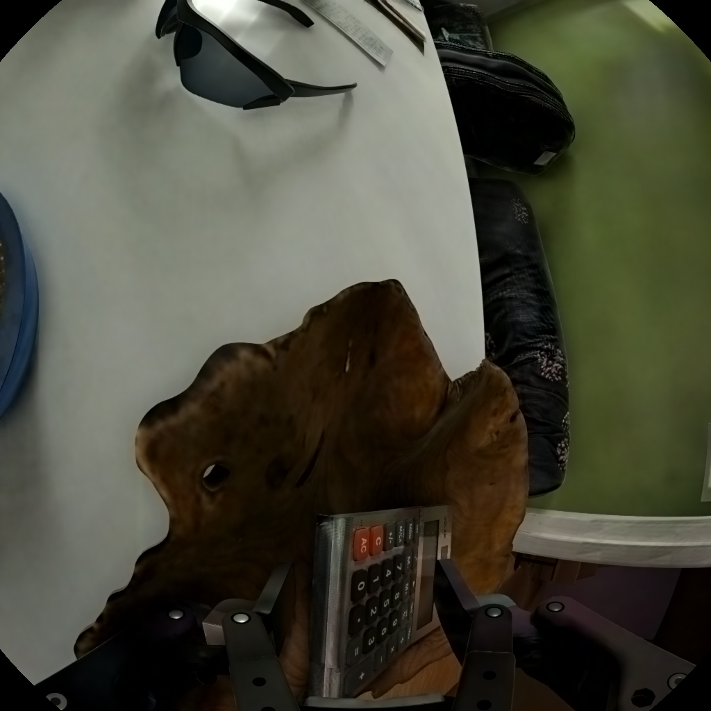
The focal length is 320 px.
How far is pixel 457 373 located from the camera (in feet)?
0.87

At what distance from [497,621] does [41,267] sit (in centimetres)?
19.4

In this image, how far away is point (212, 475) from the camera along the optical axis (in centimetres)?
8.4

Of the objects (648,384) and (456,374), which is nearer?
(456,374)

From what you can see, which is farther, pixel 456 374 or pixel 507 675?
pixel 456 374

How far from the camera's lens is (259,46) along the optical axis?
14.4 cm

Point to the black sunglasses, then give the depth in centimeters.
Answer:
(214, 64), 9.8 centimeters

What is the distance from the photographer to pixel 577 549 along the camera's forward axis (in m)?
0.53

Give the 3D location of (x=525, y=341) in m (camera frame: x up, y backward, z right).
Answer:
(0.032, -0.640, 0.379)

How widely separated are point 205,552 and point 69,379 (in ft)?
0.26

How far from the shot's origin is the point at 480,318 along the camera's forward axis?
30.9 centimetres

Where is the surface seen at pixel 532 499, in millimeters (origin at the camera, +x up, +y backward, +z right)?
(-381, -691, 467)

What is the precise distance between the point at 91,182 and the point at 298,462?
5.79 inches

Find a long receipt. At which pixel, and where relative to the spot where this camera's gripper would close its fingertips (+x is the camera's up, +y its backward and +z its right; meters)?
(341, 14), offset (0.475, -0.097, -0.019)

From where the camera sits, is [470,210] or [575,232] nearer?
[470,210]

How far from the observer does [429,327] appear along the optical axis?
0.24m

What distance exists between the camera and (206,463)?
0.08 metres

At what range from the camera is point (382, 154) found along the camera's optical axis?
0.731 feet

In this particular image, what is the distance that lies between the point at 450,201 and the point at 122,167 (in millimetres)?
293
